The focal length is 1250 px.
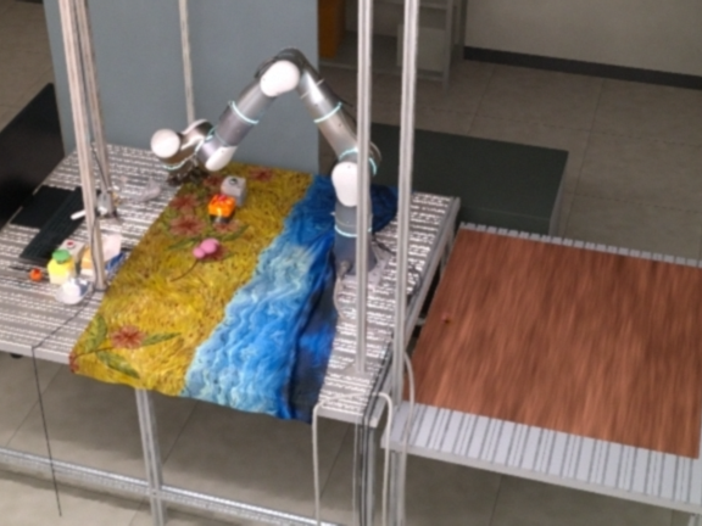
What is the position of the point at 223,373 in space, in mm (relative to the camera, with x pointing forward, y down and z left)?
(3840, 340, 393)

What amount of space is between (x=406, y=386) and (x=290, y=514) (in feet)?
1.98

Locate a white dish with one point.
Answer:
[73, 295]

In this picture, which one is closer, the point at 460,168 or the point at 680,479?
the point at 680,479

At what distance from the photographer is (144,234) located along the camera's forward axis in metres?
4.42

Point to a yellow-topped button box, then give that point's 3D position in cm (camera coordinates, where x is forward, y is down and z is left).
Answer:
(65, 263), at (416.8, 0.2, 96.0)

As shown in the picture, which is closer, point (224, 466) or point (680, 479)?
point (680, 479)

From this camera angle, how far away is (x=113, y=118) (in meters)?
4.88

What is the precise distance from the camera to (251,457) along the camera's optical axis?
15.062 ft

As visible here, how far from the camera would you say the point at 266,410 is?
3797mm

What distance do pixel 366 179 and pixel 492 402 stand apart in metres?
0.91

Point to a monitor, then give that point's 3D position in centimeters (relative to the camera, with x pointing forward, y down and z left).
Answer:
[1, 186], at (430.4, -26.5, 121.3)

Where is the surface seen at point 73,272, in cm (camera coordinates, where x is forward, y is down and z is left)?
(420.9, 3.1, 94.0)

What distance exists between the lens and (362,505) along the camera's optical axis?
3.95 meters

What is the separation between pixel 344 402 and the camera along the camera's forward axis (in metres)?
3.74

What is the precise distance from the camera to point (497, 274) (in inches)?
173.86

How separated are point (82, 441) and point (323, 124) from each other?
1579 millimetres

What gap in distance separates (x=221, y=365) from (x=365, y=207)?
2.496 feet

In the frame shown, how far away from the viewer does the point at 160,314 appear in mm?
4066

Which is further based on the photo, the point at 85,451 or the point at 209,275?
the point at 85,451
